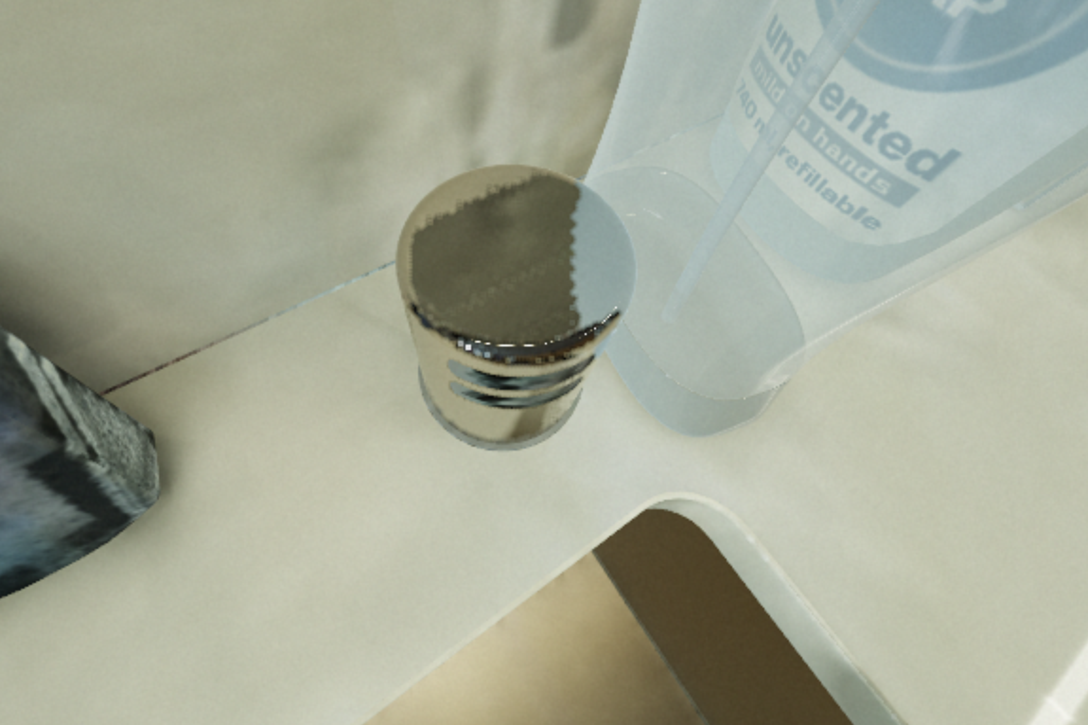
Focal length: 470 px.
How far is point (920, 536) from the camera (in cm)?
11.3
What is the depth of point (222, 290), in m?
0.12
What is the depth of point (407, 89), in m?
0.10
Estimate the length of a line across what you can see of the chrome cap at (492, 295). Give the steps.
Physical span: about 3.9 cm
Endpoints: (397, 245), (601, 354)
Span in the image = sqrt((601 - 397)^2 + (354 - 245)^2) = 231 px
